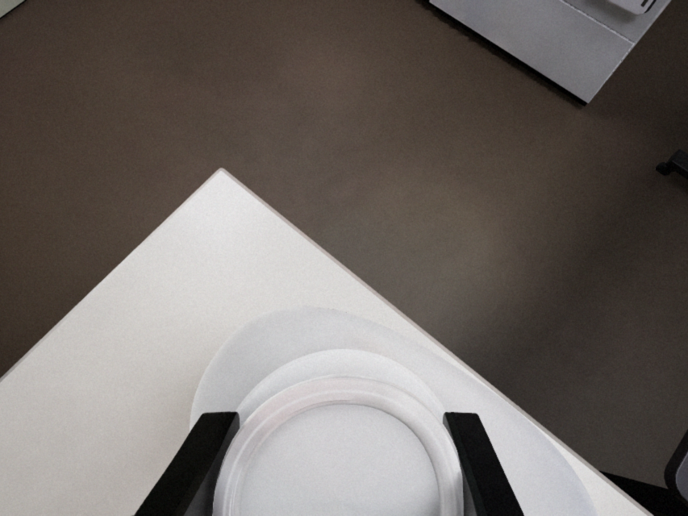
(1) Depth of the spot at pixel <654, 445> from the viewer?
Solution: The camera is 4.0 feet from the spot at pixel <654, 445>.
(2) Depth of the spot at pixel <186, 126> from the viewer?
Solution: The camera is 5.2 feet from the spot at pixel <186, 126>.
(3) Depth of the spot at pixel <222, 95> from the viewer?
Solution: The camera is 5.3 feet from the spot at pixel <222, 95>.
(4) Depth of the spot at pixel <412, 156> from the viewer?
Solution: The camera is 5.0 feet from the spot at pixel <412, 156>.
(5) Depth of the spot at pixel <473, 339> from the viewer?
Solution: The camera is 4.3 feet from the spot at pixel <473, 339>.
